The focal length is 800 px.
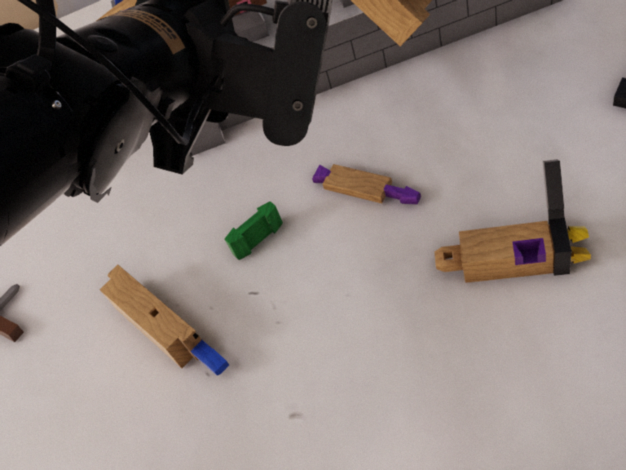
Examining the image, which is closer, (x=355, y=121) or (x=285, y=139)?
(x=285, y=139)

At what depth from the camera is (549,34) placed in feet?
2.531

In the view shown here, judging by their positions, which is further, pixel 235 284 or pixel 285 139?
pixel 235 284

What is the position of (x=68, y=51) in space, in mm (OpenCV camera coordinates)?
(-102, -76, 335)

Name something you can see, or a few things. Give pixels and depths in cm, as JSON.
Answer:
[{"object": "black bar", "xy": [550, 167], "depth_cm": 60.7}, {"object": "wooden beam", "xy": [119, 285], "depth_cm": 67.0}]

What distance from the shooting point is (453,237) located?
26.30 inches

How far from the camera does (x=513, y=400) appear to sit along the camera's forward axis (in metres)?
0.580

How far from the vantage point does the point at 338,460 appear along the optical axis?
583 mm

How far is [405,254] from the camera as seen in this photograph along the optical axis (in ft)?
2.193

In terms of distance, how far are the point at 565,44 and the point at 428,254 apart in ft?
0.856

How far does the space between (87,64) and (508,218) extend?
0.424 m

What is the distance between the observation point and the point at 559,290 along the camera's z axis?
62.0 cm

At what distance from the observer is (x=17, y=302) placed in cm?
73.0

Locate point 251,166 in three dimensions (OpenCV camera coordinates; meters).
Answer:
(-0.058, -0.065, 0.761)

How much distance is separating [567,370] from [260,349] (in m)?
0.236

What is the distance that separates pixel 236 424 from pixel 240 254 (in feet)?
0.495

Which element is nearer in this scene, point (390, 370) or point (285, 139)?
point (285, 139)

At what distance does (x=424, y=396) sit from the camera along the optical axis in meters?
0.596
